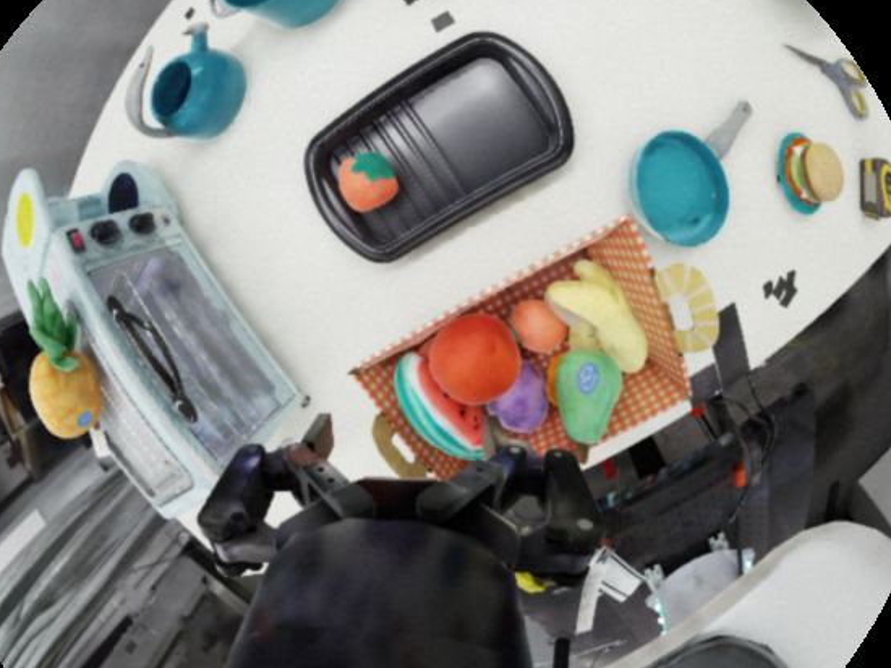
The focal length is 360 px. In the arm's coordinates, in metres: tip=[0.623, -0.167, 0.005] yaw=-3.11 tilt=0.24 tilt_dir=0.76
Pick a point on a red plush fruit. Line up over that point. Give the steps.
Red plush fruit: pixel (464, 354)
Where the gripper would land: (434, 355)
Error right in the picture ≈ 0.025 m
Error up in the picture ≈ 0.012 m
Picture right, in the arm's axes = (cos(yaw), sin(yaw)) = (cos(-3.11), sin(-3.11)) = (-1.000, -0.032)
Picture up, in the arm's axes = (-sin(yaw), cos(yaw)) = (0.032, -1.000)
Move = error right * picture right + error up * picture up = 0.025 * (-1.000, -0.032) + 0.012 * (0.032, -1.000) = (-0.025, -0.013) m
Goal = tip + move = (0.623, -0.167) + (-0.025, -0.013) = (0.598, -0.180) m
Distance to move = sqrt((-0.025)^2 + (-0.013)^2) = 0.028 m
Lined up already (within 0.02 m)? 0.028 >= 0.02, so no
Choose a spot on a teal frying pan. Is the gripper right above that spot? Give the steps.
Teal frying pan: pixel (665, 188)
Where the gripper would land: (434, 355)
Error right in the picture ≈ 0.220 m
Error up in the picture ≈ 0.160 m
Picture right, in the arm's axes = (cos(yaw), sin(yaw)) = (cos(-3.11), sin(-3.11)) = (-1.000, -0.032)
Picture up, in the arm's axes = (-sin(yaw), cos(yaw)) = (0.032, -1.000)
Move = error right * picture right + error up * picture up = 0.220 * (-1.000, -0.032) + 0.160 * (0.032, -1.000) = (-0.215, -0.167) m
Goal = tip + move = (0.623, -0.167) + (-0.215, -0.167) = (0.408, -0.334) m
Distance to move = sqrt((-0.215)^2 + (-0.167)^2) = 0.272 m
Lined up (within 0.02 m)? 0.272 >= 0.02, so no
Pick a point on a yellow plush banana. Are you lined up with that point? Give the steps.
Yellow plush banana: pixel (587, 307)
Where the gripper would land: (434, 355)
Error right in the picture ≈ 0.125 m
Error up in the picture ≈ 0.045 m
Picture right, in the arm's axes = (cos(yaw), sin(yaw)) = (cos(-3.11), sin(-3.11)) = (-1.000, -0.032)
Picture up, in the arm's axes = (-sin(yaw), cos(yaw)) = (0.032, -1.000)
Move = error right * picture right + error up * picture up = 0.125 * (-1.000, -0.032) + 0.045 * (0.032, -1.000) = (-0.124, -0.049) m
Goal = tip + move = (0.623, -0.167) + (-0.124, -0.049) = (0.499, -0.216) m
Distance to move = sqrt((-0.124)^2 + (-0.049)^2) = 0.133 m
Lined up (within 0.02 m)? 0.133 >= 0.02, so no
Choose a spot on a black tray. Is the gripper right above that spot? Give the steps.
Black tray: pixel (457, 161)
Where the gripper would land: (434, 355)
Error right in the picture ≈ 0.006 m
Error up in the picture ≈ 0.164 m
Picture right, in the arm's axes = (cos(yaw), sin(yaw)) = (cos(-3.11), sin(-3.11)) = (-1.000, -0.032)
Picture up, in the arm's axes = (-sin(yaw), cos(yaw)) = (0.032, -1.000)
Move = error right * picture right + error up * picture up = 0.006 * (-1.000, -0.032) + 0.164 * (0.032, -1.000) = (-0.001, -0.164) m
Goal = tip + move = (0.623, -0.167) + (-0.001, -0.164) = (0.622, -0.331) m
Distance to move = sqrt((-0.001)^2 + (-0.164)^2) = 0.164 m
Lined up (within 0.02 m)? 0.164 >= 0.02, so no
